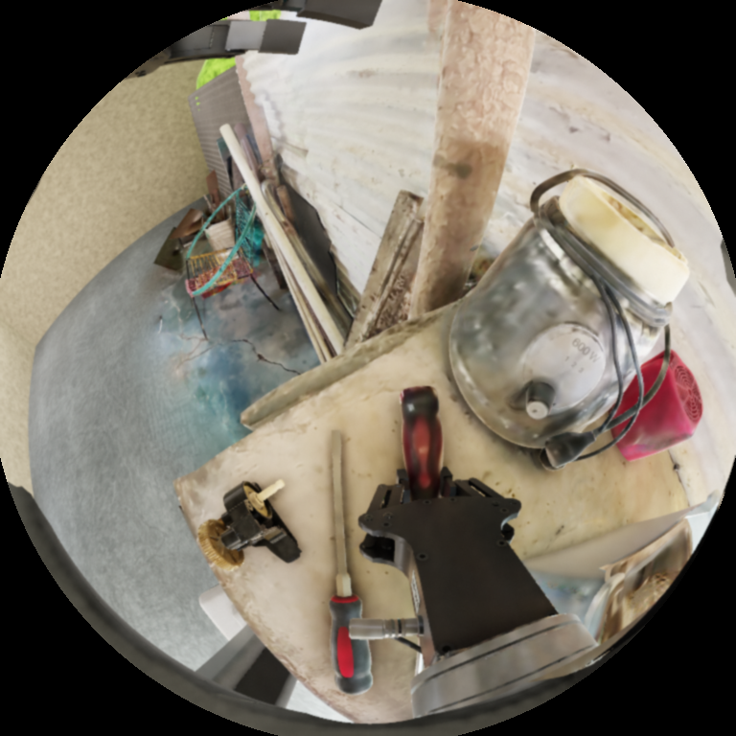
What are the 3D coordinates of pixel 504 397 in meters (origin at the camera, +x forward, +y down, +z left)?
(0.176, 0.022, -0.102)

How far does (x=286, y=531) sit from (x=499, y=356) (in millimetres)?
212

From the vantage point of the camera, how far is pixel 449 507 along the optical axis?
12.2 centimetres

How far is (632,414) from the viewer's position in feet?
0.367

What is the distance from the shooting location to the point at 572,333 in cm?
11.9

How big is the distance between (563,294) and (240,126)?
1.923 meters

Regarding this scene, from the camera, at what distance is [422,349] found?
255mm

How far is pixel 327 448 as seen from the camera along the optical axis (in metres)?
0.210

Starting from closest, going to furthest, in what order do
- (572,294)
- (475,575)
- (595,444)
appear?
(475,575) < (572,294) < (595,444)

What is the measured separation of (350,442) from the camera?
0.700 ft

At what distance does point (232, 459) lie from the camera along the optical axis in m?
0.202

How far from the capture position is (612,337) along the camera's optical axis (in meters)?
0.102

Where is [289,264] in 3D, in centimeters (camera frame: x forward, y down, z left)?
(100.8, -43.9, 32.9)

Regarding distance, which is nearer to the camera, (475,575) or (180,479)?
(475,575)

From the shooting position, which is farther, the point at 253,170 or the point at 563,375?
the point at 253,170

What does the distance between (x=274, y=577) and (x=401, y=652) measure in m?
0.129

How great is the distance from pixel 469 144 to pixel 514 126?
0.204 ft
